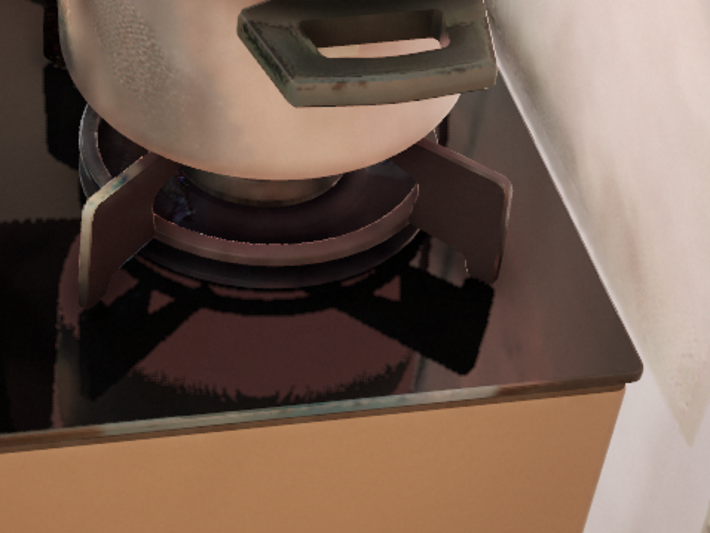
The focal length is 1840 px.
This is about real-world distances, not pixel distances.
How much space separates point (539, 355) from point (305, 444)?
9.6 centimetres

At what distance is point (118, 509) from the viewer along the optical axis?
67.0cm

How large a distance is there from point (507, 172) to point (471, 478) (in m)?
0.138

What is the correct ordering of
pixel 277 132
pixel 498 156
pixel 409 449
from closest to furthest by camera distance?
pixel 277 132 → pixel 409 449 → pixel 498 156

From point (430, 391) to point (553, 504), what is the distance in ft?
0.300

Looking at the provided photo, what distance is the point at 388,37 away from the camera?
58.0 cm

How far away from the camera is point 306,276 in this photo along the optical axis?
70.5cm

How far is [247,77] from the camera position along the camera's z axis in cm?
62.3

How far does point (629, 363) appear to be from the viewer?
69.4 centimetres

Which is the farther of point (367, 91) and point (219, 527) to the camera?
point (219, 527)

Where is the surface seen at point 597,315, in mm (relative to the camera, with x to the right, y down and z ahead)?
(94, 19, 712)

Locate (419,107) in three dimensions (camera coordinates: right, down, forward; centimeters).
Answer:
(2.3, -5.7, 66.1)

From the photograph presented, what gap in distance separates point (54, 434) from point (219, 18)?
0.510 feet

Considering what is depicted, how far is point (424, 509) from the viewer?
713 millimetres

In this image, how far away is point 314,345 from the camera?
683 millimetres

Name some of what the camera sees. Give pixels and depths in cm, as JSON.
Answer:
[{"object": "burner grate", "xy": [476, 207], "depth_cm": 69.6}]

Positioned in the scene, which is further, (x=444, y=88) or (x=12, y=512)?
(x=12, y=512)

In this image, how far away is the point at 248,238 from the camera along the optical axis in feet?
2.348
